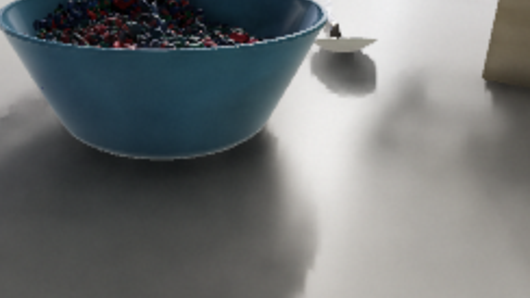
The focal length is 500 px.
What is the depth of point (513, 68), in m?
0.33
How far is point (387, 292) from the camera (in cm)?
17.7
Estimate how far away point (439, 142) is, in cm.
26.9
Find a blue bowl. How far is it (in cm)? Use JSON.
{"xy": [133, 92], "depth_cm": 21.0}
